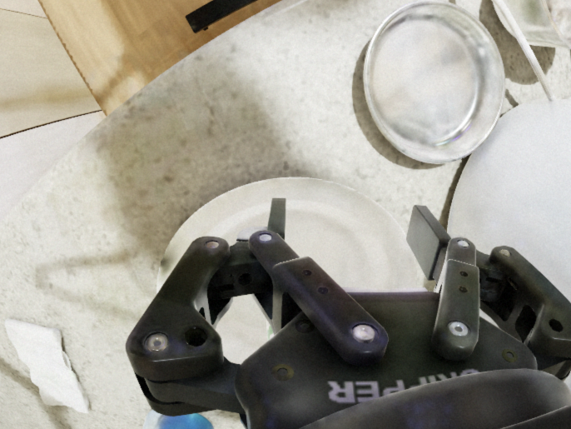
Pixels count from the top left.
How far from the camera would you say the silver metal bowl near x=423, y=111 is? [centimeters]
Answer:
Roughly 25.8 cm.
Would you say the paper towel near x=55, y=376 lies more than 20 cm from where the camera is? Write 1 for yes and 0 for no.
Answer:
1
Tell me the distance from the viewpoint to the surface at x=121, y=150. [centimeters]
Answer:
Roughly 25.2 cm.
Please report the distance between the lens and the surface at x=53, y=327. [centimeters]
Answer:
Roughly 31.6 cm.
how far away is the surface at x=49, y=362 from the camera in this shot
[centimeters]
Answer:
Roughly 32.4 cm.
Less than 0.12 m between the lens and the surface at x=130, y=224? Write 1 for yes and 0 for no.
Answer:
0
